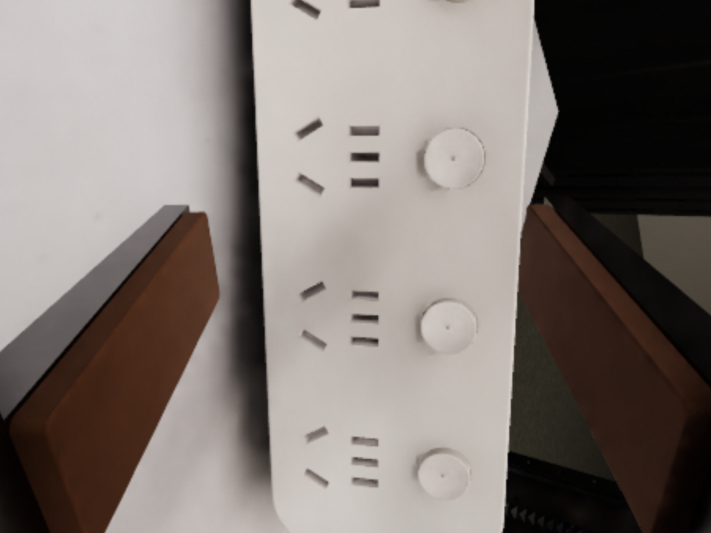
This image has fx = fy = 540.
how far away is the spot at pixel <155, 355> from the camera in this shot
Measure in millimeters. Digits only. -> 62
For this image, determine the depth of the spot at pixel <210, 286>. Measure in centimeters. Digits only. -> 8.4
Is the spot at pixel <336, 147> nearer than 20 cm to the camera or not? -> Yes.
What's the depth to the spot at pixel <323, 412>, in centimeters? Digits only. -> 15.2
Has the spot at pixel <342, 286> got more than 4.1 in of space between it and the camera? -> Yes.
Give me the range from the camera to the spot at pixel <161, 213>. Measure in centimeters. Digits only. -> 8.1
